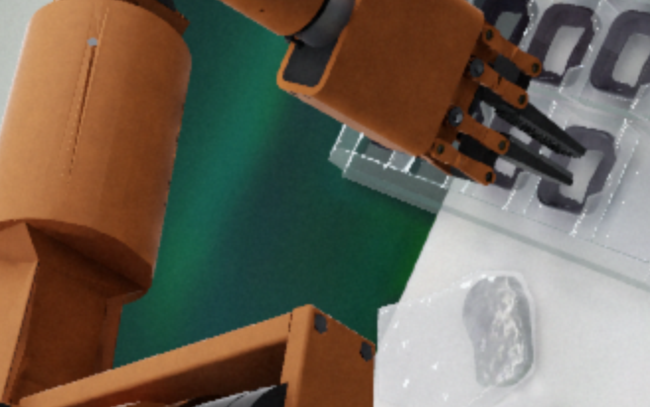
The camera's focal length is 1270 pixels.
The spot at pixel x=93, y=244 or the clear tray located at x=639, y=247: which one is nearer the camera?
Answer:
Of the spot at pixel x=93, y=244 and the clear tray located at x=639, y=247, the one in front from the camera's view is the spot at pixel x=93, y=244.
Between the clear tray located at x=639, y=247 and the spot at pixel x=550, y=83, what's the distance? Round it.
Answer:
In the real scene, the clear tray located at x=639, y=247 and the spot at pixel x=550, y=83 are separated by 0.14 meters, point to point.
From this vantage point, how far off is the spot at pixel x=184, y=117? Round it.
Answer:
Seen from the camera, the spot at pixel x=184, y=117 lies at a depth of 1.13 meters.
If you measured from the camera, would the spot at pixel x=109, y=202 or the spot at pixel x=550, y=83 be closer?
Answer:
Looking at the spot at pixel x=109, y=202 and the spot at pixel x=550, y=83, what sits nearer the lens is the spot at pixel x=109, y=202.
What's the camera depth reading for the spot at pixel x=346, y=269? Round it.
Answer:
The spot at pixel x=346, y=269 is at a depth of 0.91 meters.
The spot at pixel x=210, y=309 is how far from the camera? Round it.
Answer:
The distance between the lens and the spot at pixel x=210, y=309 is 1.01 meters.
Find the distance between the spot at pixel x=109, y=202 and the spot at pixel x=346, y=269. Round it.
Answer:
Straight-line distance, the spot at pixel x=109, y=202 to the spot at pixel x=346, y=269: 0.52 meters.
